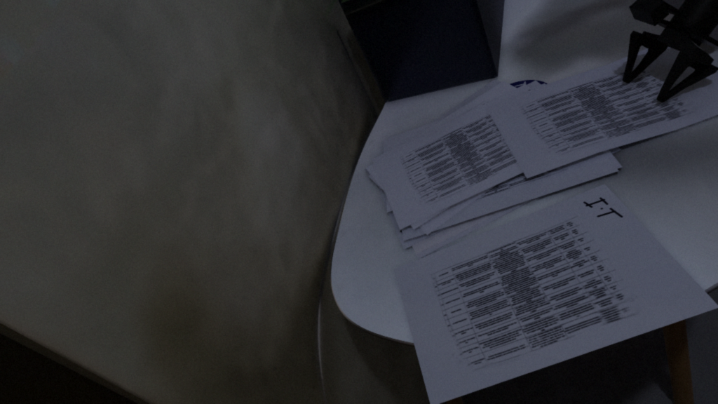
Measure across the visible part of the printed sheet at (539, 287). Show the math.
Real size ~ 33.0 cm
Opposite edges: (410, 332), (662, 245)
Apparent size = sqrt((662 - 410)**2 + (332 - 245)**2) = 267 px
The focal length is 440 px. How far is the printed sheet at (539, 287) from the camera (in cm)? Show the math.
Distance from the camera = focal length * real size / apparent size = 440 * 33.0 / 267 = 54.4 cm
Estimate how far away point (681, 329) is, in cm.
82.5
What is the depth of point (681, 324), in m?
0.817
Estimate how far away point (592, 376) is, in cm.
113.0
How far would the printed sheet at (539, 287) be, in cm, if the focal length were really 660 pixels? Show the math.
Distance from the camera = focal length * real size / apparent size = 660 * 33.0 / 267 = 81.6 cm
